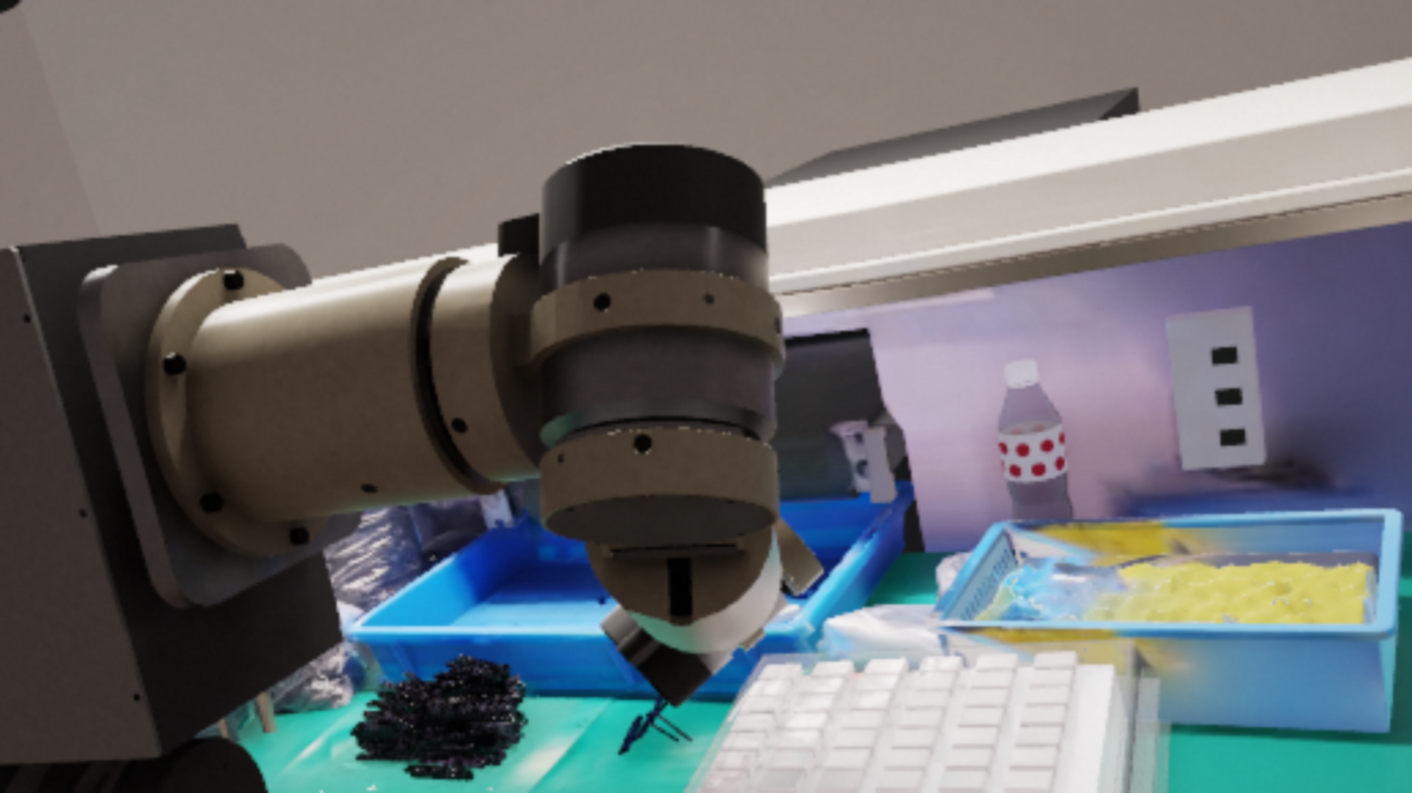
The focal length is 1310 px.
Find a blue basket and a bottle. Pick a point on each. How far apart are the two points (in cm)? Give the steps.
Blue basket: at (1188, 586), depth ≈ 106.6 cm
Bottle: at (1035, 479), depth ≈ 129.1 cm
Offset across the image ≈ 10.5 cm
Depth offset = 129.1 - 106.6 = 22.5 cm
Distance = sqrt(offset across the image^2 + depth offset^2) = sqrt(10.5^2 + 22.5^2) = 24.8 cm
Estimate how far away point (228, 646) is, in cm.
73.2
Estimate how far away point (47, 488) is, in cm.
65.5
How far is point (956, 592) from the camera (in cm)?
111.8
